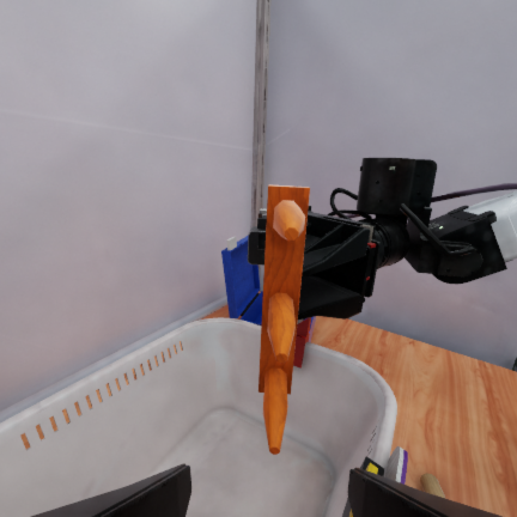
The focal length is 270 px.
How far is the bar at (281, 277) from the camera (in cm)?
13.9
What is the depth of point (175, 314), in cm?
70.4
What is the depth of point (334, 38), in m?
0.674
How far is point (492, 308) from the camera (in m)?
0.631
